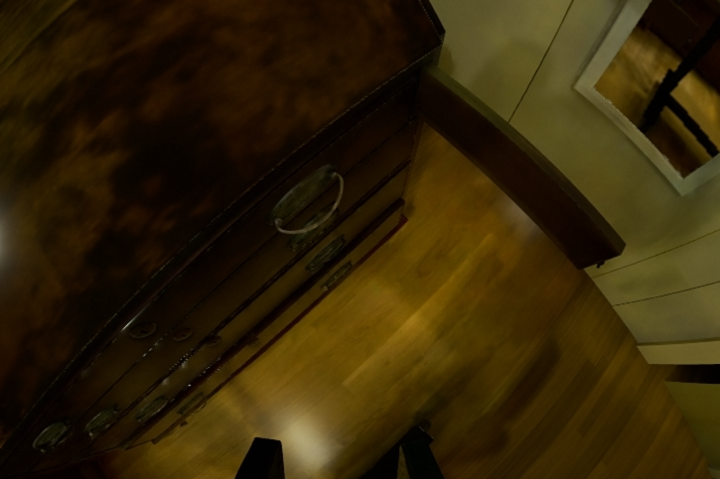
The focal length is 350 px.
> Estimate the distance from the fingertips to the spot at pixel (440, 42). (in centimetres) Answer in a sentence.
The gap from the gripper tips to the spot at pixel (440, 42) is around 40.4 cm.
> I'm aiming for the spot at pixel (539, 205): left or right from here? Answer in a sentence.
In this image, the spot at pixel (539, 205) sits on the gripper's right.
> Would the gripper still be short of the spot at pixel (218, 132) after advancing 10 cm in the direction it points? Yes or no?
yes
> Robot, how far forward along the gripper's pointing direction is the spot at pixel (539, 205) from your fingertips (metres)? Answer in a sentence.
The remaining forward travel before the fingers are even with the spot at pixel (539, 205) is 0.307 m.
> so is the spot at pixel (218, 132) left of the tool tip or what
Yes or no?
yes
